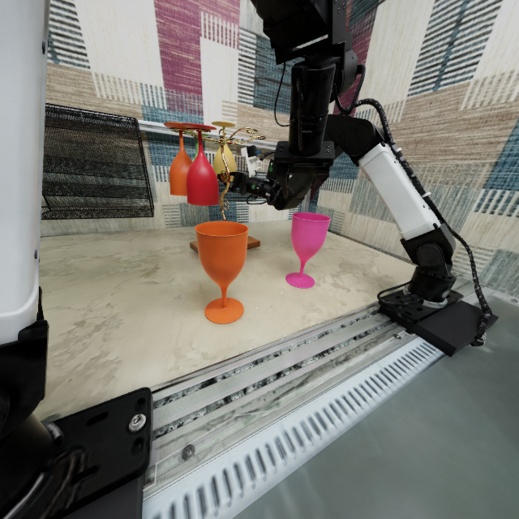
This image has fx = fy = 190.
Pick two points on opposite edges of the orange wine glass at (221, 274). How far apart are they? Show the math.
Actual size ≈ 18.4 cm
Edge pixels: (221, 221), (221, 324)
Size in the image = 324 − 221 = 103 px
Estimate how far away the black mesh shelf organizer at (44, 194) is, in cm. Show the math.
Actual size ≈ 33.2 cm
Edge pixels: (97, 111), (97, 218)
Size in the image = 218 − 111 = 107 px
Distance = focal length × actual size ÷ size in the image = 190 × 33.2 ÷ 107 = 59.0 cm
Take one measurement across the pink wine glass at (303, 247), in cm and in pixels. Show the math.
Actual size ≈ 18.3 cm
Edge pixels: (294, 286), (312, 213)
Size in the image = √((312 − 294)² + (286 − 213)²) = 75 px
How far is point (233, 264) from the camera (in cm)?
28.9
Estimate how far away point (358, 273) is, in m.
0.540
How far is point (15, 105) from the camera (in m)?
0.084
